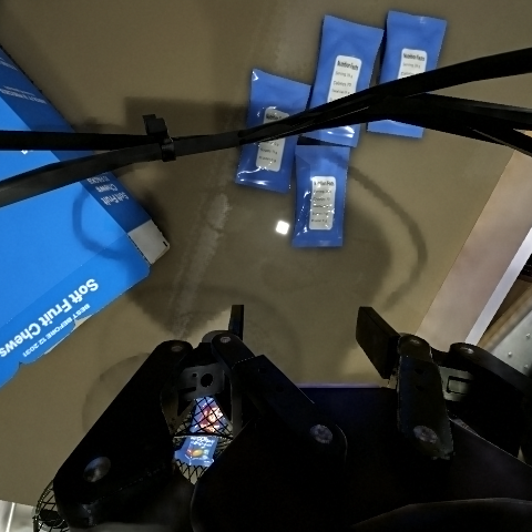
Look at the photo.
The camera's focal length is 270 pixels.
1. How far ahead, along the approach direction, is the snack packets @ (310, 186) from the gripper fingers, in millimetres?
98 mm more.
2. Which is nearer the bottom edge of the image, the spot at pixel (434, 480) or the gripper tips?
The spot at pixel (434, 480) is nearer the bottom of the image than the gripper tips.
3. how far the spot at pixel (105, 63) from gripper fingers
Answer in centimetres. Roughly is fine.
I estimate 25 cm.
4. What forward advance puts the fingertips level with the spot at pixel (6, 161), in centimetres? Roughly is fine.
6 cm in the pointing direction.
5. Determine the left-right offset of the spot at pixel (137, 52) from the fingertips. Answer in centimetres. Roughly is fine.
12 cm left or so.
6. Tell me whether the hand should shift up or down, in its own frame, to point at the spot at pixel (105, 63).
Move the gripper up.
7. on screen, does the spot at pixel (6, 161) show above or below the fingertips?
In the camera image, the spot at pixel (6, 161) is above the fingertips.
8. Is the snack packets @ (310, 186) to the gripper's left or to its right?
right
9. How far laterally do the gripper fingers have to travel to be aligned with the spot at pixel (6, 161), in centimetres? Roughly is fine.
20 cm left or so.
